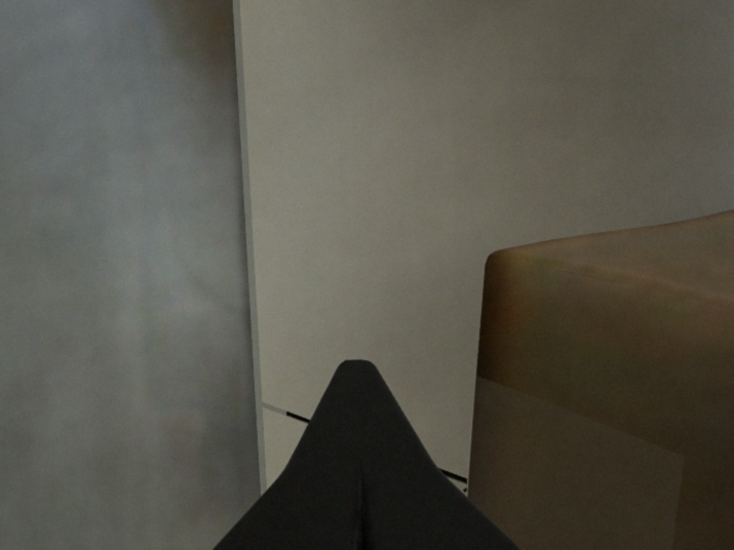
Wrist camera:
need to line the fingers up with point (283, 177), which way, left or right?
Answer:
left
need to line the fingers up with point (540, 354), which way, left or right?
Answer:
right
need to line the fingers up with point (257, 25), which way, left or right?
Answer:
left
